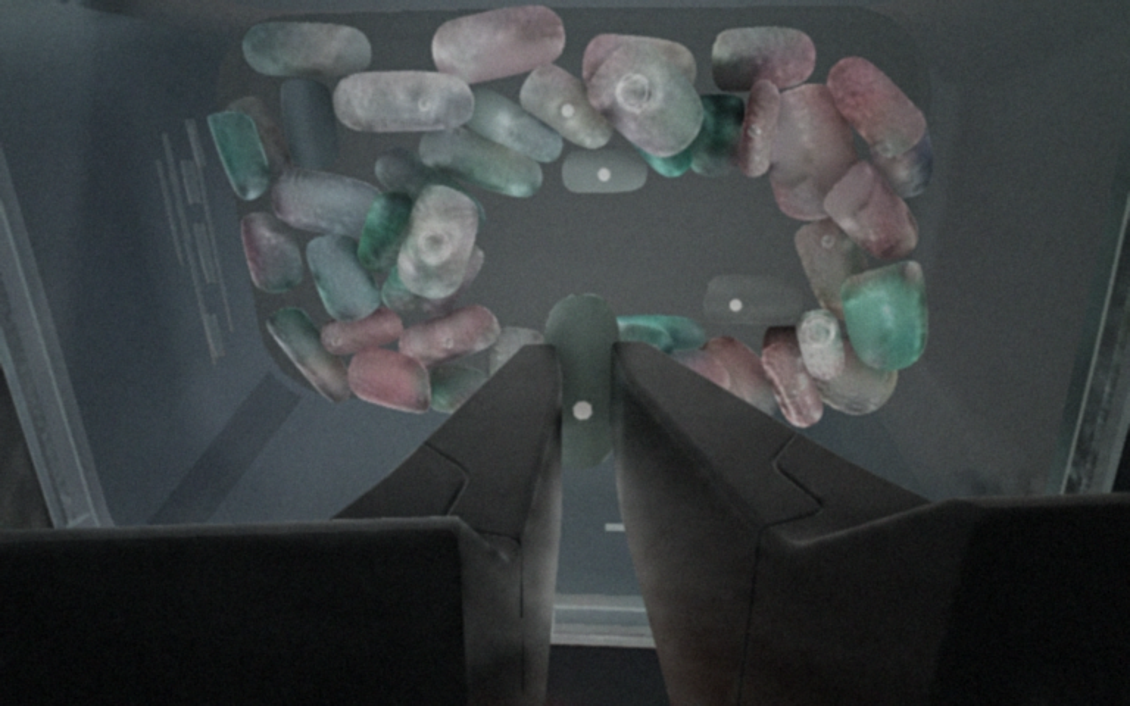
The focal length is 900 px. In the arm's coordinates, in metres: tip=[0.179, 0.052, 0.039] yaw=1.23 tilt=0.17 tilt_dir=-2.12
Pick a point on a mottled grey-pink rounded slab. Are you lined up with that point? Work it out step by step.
Mottled grey-pink rounded slab: at (740, 49)
Going straight down, the gripper lands at: (611, 222)
Gap right in the image ≈ 0.022 m
Gap up in the image ≈ 0.033 m
Image right, in the arm's axes = (cos(yaw), sin(yaw)) = (cos(1.23), sin(1.23)) = (0.334, 0.942)
Image up, in the arm's axes = (-sin(yaw), cos(yaw)) = (-0.942, 0.334)
Move = gap right × image right + gap up × image up = 0.022 × (0.334, 0.942) + 0.033 × (-0.942, 0.334) = (-0.024, 0.032) m
New position = tip + move = (0.179, 0.052) + (-0.024, 0.032) = (0.155, 0.084) m
Length of the move = √((-0.024)² + 0.032²) = 0.040 m
Lined up (within 0.02 m)? 0.040 ≥ 0.02, so no
